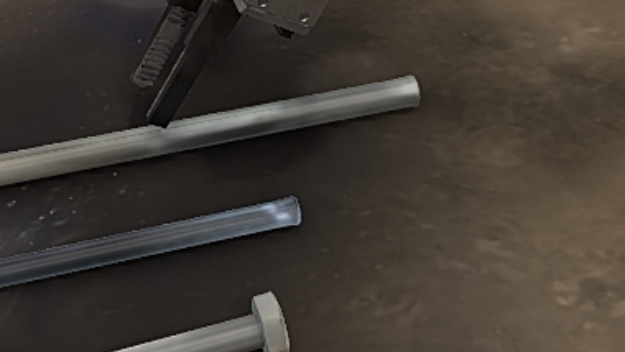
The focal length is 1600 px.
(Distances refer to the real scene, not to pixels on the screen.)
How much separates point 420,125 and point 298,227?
118 millimetres

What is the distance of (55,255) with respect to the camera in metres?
0.866

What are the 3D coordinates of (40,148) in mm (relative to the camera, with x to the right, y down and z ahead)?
(-159, -16, 935)

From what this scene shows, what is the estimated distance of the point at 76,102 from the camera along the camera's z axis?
1002 mm

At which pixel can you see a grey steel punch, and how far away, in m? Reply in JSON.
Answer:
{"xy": [365, 99], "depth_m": 0.969}

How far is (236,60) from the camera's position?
103.4 centimetres

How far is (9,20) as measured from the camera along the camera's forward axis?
1.078m

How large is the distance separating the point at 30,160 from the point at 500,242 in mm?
275

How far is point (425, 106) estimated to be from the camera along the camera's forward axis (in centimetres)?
98.9

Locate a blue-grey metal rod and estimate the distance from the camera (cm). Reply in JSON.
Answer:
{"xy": [69, 260], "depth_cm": 86.7}

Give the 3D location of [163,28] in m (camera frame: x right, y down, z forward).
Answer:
(-0.087, -0.086, 0.933)

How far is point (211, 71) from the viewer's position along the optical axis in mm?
1024

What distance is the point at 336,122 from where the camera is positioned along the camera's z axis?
97.8 centimetres

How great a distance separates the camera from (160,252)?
882mm

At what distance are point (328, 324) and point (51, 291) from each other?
152 millimetres

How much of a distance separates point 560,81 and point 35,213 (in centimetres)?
33.6
